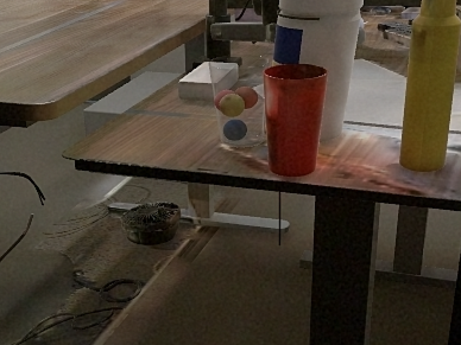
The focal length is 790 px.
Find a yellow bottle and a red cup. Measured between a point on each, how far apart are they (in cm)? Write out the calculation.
Yellow bottle: pixel (423, 104), depth ≈ 94.4 cm
Red cup: pixel (286, 96), depth ≈ 93.5 cm
Difference across the image ≈ 16.6 cm
Depth difference = 94.4 − 93.5 = 0.9 cm
Straight-line distance = √(difference across the image² + depth difference²) = √(16.6² + 0.9²) = 16.6 cm
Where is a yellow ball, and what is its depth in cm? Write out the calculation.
Location: (234, 104)
Opposite edges: (215, 105), (252, 105)
Apparent span = 252 − 215 = 37 px
Physical span ≈ 5.2 cm
Depth = focal length × physical span / apparent span = 790 × 5.2 / 37 = 111.0 cm
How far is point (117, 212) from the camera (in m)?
2.828
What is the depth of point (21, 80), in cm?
119.4
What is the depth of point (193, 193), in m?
2.699
